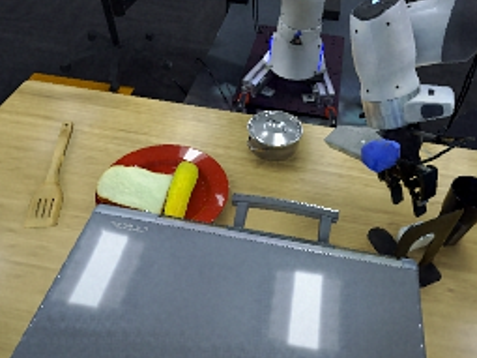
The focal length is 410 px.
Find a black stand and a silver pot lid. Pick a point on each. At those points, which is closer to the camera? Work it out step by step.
Black stand: pixel (397, 250), depth ≈ 65.9 cm
Silver pot lid: pixel (290, 132), depth ≈ 89.3 cm
Depths: 65.9 < 89.3
Closer: black stand
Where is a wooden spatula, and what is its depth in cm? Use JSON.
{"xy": [53, 192], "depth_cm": 81.0}
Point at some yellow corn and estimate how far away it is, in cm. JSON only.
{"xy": [180, 190], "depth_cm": 78.8}
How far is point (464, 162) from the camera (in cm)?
95.0
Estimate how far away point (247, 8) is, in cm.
155.7
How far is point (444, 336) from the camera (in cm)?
67.3
